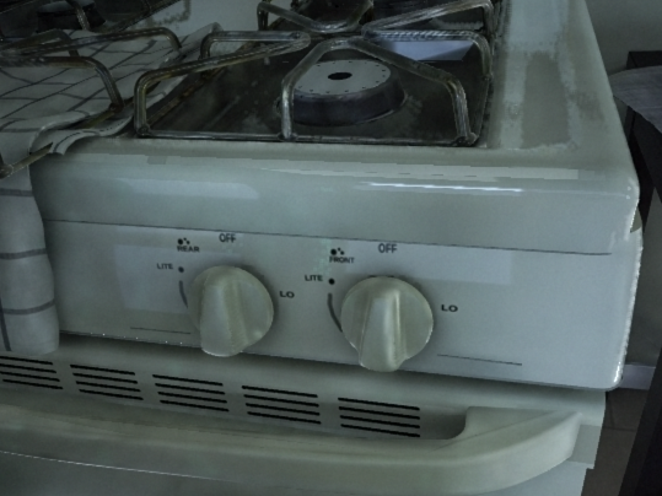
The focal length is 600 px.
the stove knob near <387, 314> camera distance ... 294mm.
pixel <62, 69> observed depth ... 500mm.
camera proximity pixel <393, 74> vs pixel <332, 333> ... Pixel <332, 333>.
pixel <421, 389> depth estimate ... 346mm.
